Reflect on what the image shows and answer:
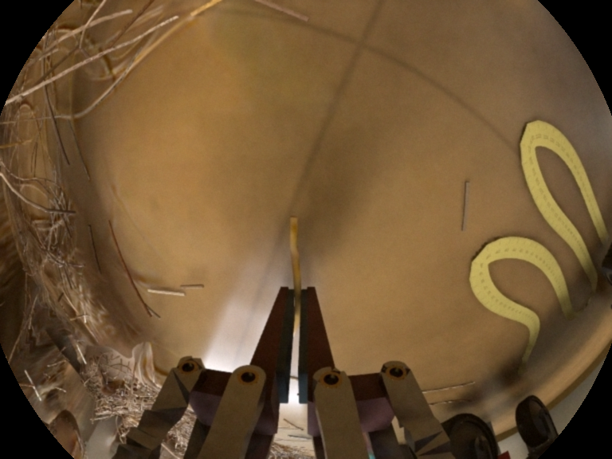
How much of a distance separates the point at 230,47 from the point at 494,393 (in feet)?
1.967

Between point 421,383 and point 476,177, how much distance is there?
9.32 inches

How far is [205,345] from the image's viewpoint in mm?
188

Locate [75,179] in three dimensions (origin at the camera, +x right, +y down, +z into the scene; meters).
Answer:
(-0.212, -0.046, 0.125)

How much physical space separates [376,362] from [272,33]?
25.8cm

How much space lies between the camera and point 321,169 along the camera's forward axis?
0.114 meters

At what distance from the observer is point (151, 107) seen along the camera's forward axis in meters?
0.102

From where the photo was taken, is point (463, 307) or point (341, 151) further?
point (463, 307)

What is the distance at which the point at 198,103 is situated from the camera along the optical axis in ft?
0.334

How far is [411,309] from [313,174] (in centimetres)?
12.1

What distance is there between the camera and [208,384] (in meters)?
0.050

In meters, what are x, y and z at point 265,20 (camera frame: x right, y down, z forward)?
(-0.021, -0.110, 0.081)

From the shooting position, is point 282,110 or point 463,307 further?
point 463,307

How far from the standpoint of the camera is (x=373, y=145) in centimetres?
10.6

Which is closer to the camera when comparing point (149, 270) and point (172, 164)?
point (172, 164)

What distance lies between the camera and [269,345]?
7.1 cm

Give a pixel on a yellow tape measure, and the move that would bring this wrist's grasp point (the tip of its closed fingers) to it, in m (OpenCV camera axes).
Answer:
[551, 269], offset (0.247, -0.002, 0.006)

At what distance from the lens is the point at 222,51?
8.9 cm
